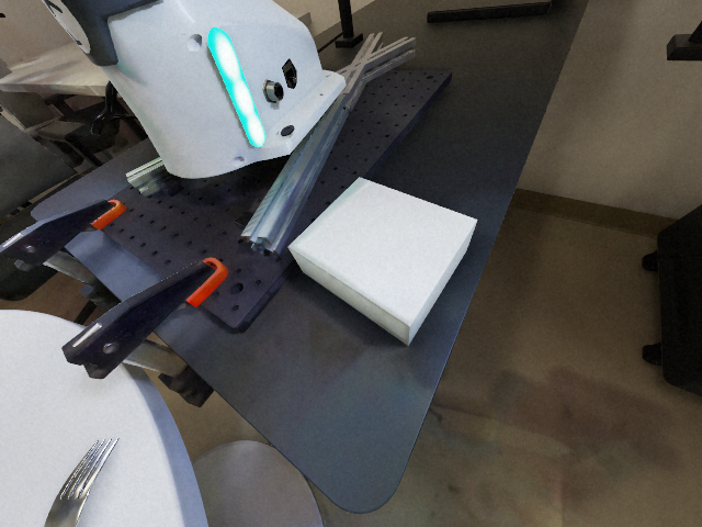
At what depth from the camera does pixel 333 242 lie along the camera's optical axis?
0.578ft

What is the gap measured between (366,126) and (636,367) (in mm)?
1111

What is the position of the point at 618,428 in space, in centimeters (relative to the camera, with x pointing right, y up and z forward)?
(76.3, -47.2, 69.2)

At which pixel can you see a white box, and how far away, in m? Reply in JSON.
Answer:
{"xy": [393, 258], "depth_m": 0.159}

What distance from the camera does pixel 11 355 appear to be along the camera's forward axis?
0.875 ft

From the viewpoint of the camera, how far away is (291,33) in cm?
22.4

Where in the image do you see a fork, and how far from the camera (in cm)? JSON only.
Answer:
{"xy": [68, 513], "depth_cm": 16.8}

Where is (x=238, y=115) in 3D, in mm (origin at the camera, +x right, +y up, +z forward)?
(-90, 118, 193)

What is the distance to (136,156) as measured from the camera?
0.414m

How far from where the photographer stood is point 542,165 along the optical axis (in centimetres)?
100.8

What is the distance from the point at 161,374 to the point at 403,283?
0.765 feet

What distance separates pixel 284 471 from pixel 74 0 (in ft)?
3.269

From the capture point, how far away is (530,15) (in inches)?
18.84

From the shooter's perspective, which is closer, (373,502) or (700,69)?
(373,502)

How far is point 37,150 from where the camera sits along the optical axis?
89.8 centimetres

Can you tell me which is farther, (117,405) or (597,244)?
(597,244)

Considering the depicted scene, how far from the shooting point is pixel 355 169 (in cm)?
26.6

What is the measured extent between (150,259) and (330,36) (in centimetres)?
74.1

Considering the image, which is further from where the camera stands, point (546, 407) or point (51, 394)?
point (546, 407)
